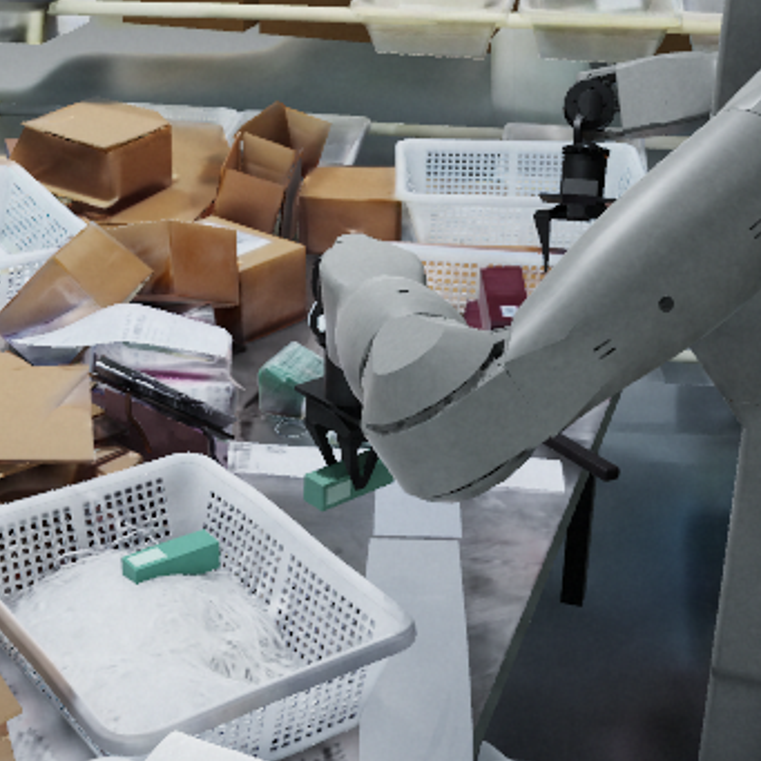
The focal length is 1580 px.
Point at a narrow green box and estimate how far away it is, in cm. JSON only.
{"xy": [318, 492], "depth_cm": 157.6}
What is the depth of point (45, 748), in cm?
140.5
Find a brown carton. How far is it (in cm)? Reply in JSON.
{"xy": [184, 248], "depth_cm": 209.6}
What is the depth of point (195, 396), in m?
1.90
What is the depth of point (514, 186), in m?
2.71
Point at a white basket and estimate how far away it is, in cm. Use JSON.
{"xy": [525, 208], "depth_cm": 244.2}
